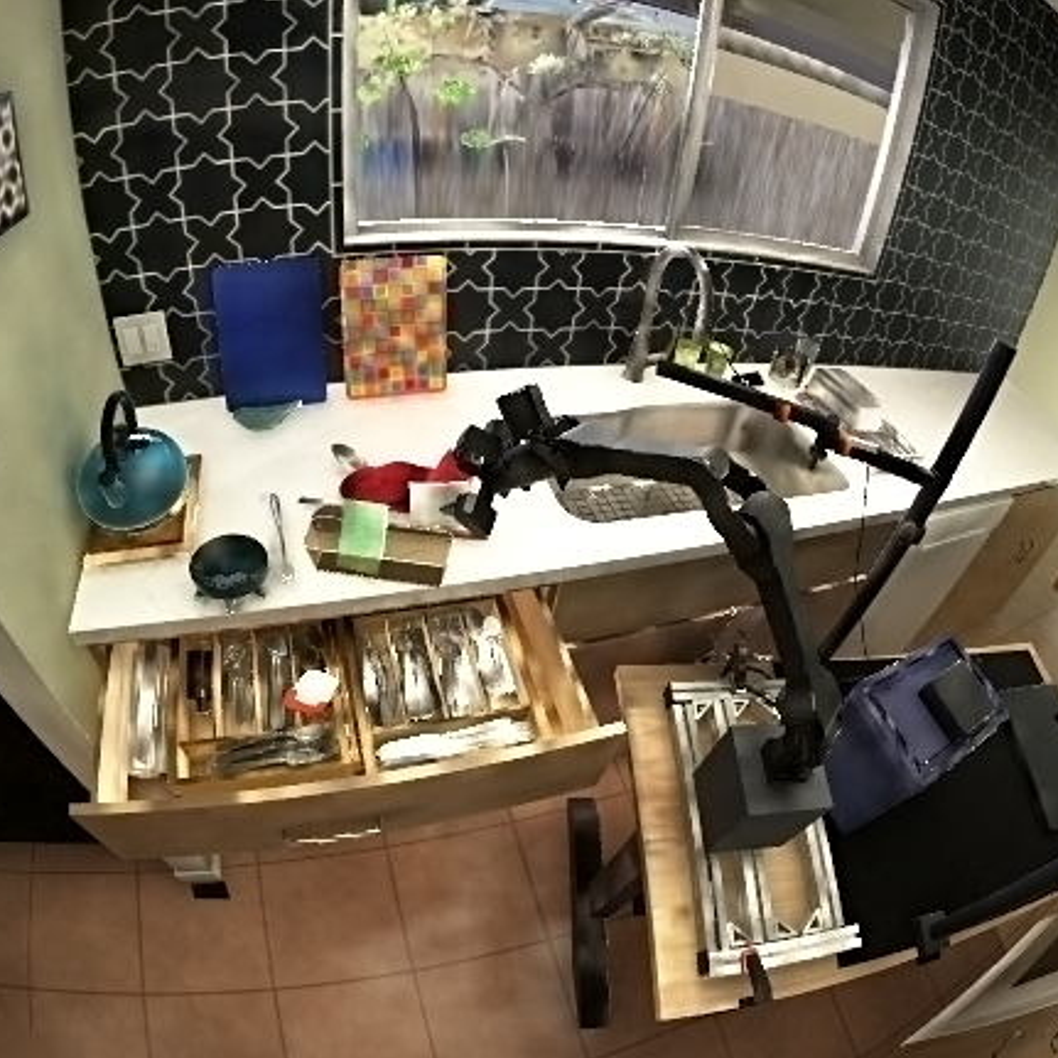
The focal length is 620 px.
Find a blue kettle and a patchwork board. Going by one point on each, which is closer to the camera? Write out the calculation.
Blue kettle: pixel (128, 457), depth ≈ 90.8 cm
Patchwork board: pixel (403, 349), depth ≈ 132.0 cm
Comparison: 90.8 < 132.0
Closer to the camera: blue kettle
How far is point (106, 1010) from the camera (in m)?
1.046
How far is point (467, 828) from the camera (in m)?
1.541
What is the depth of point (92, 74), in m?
0.792
